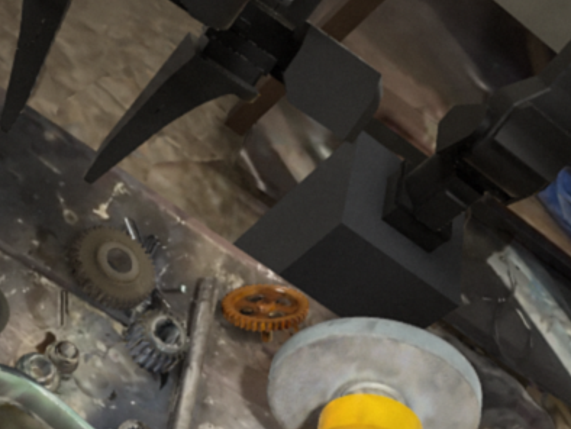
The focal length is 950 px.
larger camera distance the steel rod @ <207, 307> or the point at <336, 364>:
The steel rod @ <207, 307>.
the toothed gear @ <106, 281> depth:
0.602 meters.
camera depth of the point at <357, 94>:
0.352 meters.
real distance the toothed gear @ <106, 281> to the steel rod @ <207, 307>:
0.078 meters.
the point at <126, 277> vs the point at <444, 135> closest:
The point at <126, 277>.
